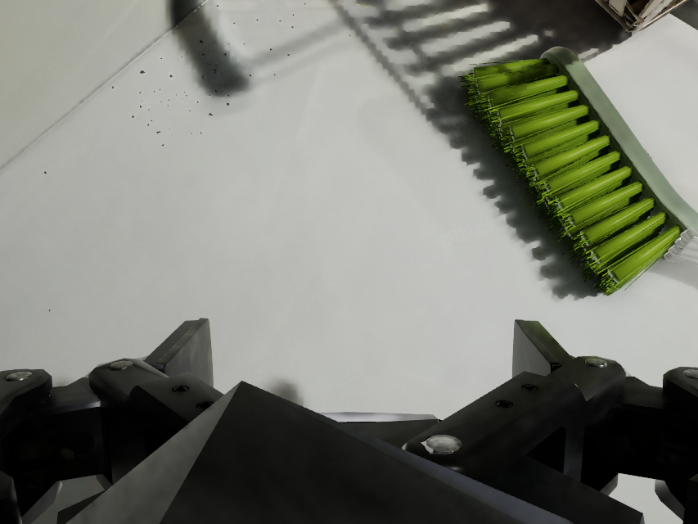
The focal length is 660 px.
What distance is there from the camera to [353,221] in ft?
1.078

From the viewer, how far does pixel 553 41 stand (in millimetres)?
351

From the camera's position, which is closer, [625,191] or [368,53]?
[625,191]

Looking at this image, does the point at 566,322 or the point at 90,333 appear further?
the point at 90,333

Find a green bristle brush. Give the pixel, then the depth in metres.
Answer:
(565, 98), 0.302 metres

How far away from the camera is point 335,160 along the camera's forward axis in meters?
0.341

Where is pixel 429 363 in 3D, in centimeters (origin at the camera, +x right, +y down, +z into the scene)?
(3.7, 4.7, 30.1)

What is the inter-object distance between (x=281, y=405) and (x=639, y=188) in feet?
0.881

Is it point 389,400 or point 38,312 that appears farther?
point 38,312

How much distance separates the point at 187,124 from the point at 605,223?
221 millimetres

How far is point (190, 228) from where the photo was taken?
1.106ft

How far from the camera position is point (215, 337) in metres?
0.316

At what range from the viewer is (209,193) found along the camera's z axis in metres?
0.342

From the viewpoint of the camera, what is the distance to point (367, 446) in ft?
0.203

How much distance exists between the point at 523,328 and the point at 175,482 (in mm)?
134

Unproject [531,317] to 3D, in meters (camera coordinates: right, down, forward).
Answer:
(0.085, 0.026, 0.303)

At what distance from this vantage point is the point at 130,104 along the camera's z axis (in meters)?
0.366

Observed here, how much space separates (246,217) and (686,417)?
0.247 metres
